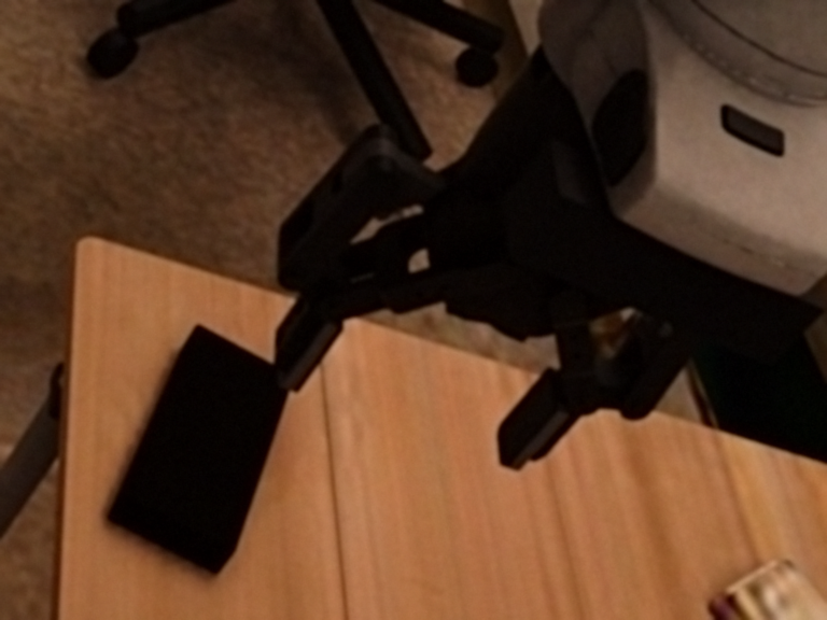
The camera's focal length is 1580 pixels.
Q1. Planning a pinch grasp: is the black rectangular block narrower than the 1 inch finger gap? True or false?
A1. false

